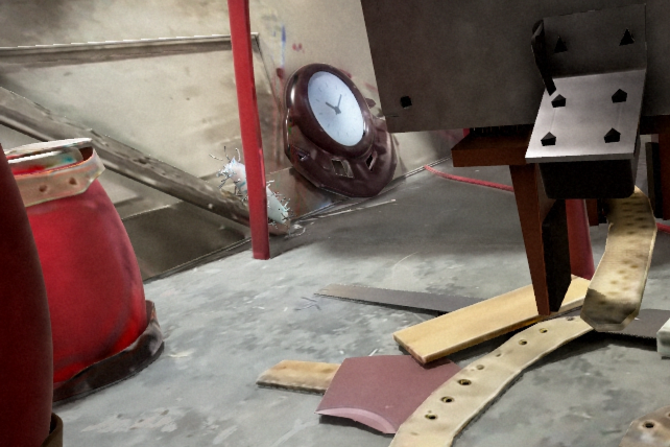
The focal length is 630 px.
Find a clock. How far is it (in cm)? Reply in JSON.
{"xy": [317, 108], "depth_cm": 121.7}
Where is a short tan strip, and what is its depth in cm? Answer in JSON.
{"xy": [313, 376], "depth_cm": 55.8}
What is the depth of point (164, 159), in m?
0.988
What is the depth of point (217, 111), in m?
1.081
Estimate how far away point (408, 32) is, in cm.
20.0
